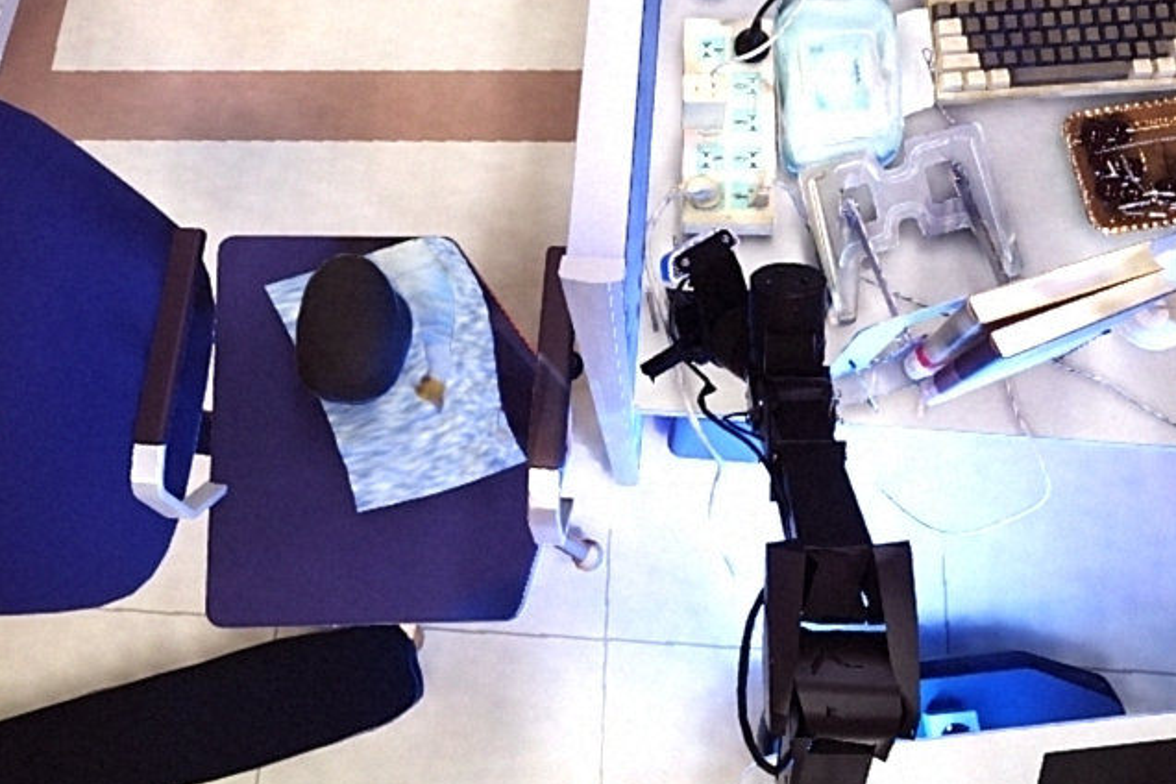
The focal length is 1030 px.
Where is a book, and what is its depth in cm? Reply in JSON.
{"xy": [984, 363], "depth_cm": 80.2}
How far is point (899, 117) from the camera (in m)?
1.036
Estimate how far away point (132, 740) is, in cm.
153.8
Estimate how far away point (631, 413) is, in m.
1.010
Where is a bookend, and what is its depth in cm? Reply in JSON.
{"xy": [838, 237], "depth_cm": 101.8}
